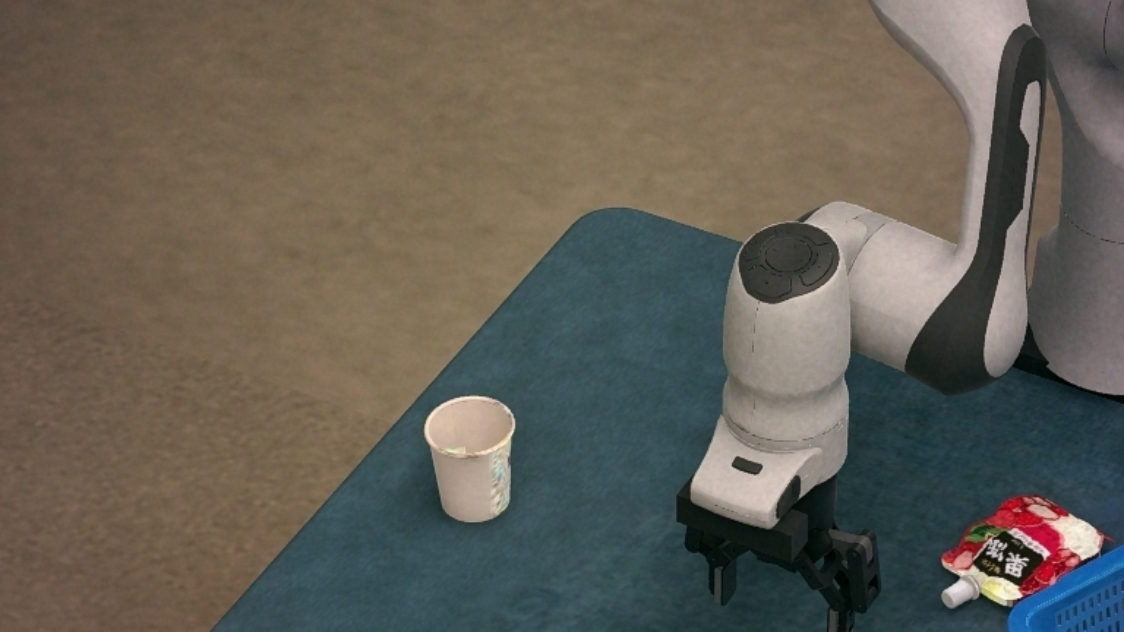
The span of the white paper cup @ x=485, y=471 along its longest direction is 0.10m.
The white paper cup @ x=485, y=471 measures 0.06m across.
